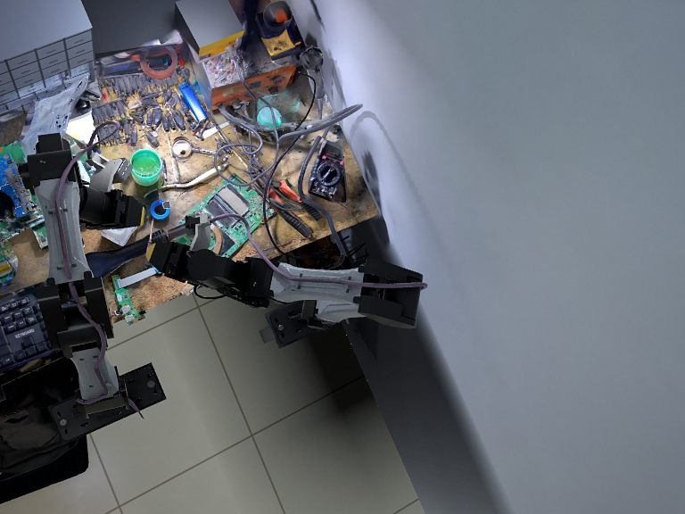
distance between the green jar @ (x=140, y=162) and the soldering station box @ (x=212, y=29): 0.31 m
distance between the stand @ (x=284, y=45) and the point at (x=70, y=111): 0.45 m
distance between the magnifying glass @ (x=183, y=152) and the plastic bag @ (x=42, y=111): 0.29 m
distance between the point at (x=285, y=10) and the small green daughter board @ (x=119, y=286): 0.64 m
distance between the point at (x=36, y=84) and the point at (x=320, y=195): 0.60 m
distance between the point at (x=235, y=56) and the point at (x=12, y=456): 1.22 m
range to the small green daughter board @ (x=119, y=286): 1.51 m
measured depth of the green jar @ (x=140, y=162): 1.52 m
